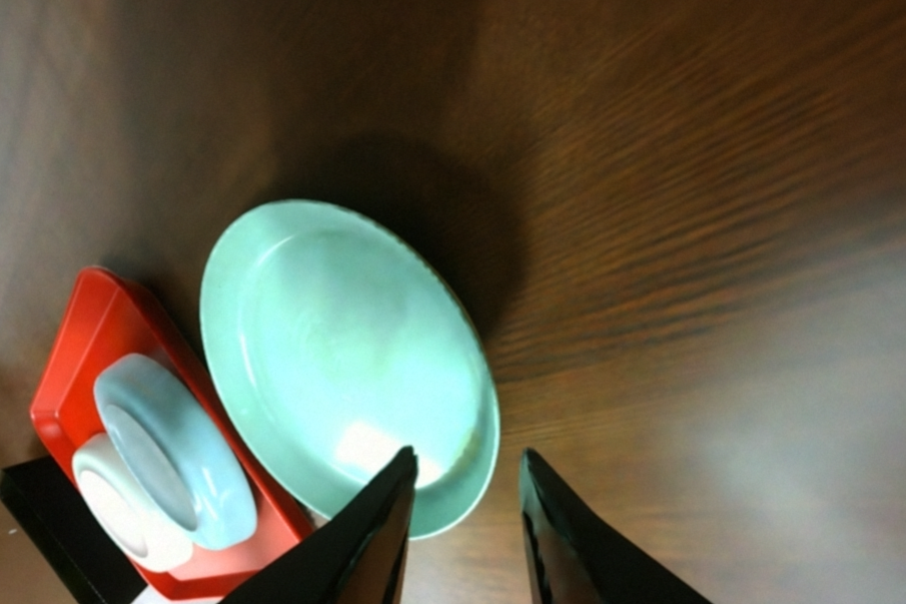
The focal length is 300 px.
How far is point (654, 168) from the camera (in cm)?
9.9
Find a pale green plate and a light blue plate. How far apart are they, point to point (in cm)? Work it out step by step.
Pale green plate: pixel (307, 309), depth ≈ 16.9 cm
Light blue plate: pixel (200, 481), depth ≈ 20.6 cm
Offset in the image plane ≈ 14.7 cm
Depth offset = 20.6 − 16.9 = 3.7 cm
Straight-line distance = √(offset in the image plane² + depth offset²) = √(14.7² + 3.7²) = 15.2 cm
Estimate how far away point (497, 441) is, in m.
0.124
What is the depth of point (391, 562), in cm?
6.4
